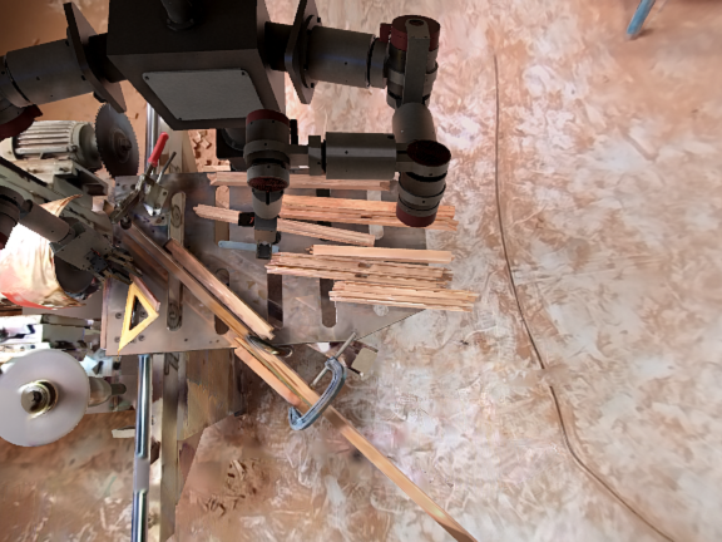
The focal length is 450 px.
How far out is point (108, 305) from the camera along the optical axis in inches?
50.19

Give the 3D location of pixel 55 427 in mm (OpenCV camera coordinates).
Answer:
(-778, 398, 1182)

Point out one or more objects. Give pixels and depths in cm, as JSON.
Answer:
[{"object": "long wooden strip", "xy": [281, 259], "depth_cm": 125.0}, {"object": "round saw blade", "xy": [59, 390], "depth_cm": 120.2}, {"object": "chrome rod", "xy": [141, 494], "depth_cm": 125.2}, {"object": "light brown wooden strip", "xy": [193, 269], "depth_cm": 125.7}, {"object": "yellow triangle square", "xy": [146, 292], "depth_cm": 117.6}]

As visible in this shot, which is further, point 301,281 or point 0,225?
point 301,281

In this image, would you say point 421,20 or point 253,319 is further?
point 253,319

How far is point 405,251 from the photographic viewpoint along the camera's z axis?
1.24 m

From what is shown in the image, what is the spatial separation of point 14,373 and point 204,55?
3.223 feet

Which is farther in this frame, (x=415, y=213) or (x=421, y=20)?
(x=421, y=20)

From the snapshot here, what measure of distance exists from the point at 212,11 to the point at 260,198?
40.6cm

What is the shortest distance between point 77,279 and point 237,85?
66.2 centimetres

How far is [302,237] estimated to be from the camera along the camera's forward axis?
1296mm

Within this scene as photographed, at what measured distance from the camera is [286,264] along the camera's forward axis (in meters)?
1.25

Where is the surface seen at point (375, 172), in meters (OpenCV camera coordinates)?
(0.023, -0.151, 0.688)

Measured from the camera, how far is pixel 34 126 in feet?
4.58

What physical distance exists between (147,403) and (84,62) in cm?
88.8

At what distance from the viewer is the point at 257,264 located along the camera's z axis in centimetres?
128.5

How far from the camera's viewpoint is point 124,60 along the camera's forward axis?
85.0 cm

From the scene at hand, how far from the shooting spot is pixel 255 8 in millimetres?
846
